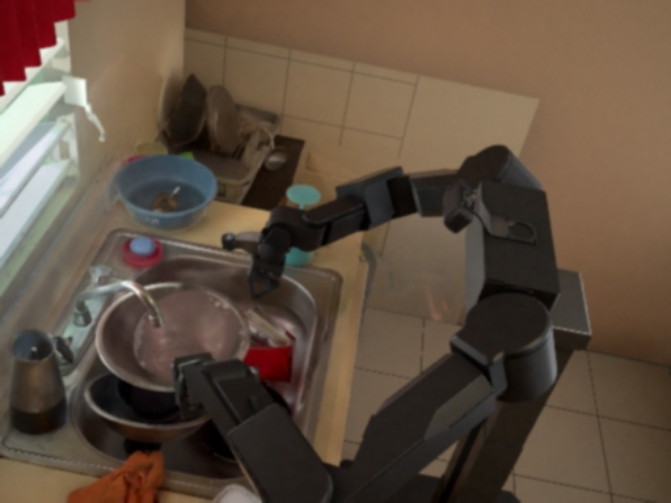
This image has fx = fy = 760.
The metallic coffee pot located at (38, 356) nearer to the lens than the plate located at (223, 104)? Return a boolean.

true

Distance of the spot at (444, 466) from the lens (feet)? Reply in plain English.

It's roughly 8.2 feet from the lens.

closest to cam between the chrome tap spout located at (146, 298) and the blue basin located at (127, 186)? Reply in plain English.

That's the chrome tap spout.

